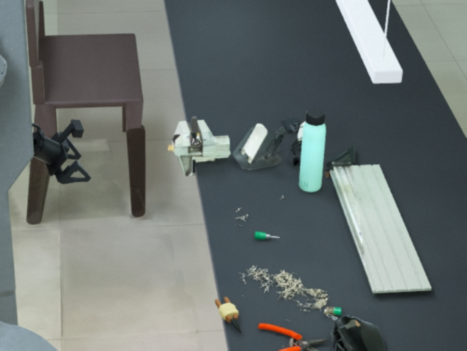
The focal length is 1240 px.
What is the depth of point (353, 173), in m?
3.354
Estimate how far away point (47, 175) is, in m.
4.457
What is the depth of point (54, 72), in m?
4.537
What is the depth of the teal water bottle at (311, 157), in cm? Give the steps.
Real size: about 6.1 cm
Opposite edges: (300, 156), (323, 158)
Apparent size = sqrt((323 - 300)^2 + (158 - 156)^2) = 23 px
Distance from the camera = focal length * real size / apparent size = 1240 * 6.1 / 23 = 328.9 cm
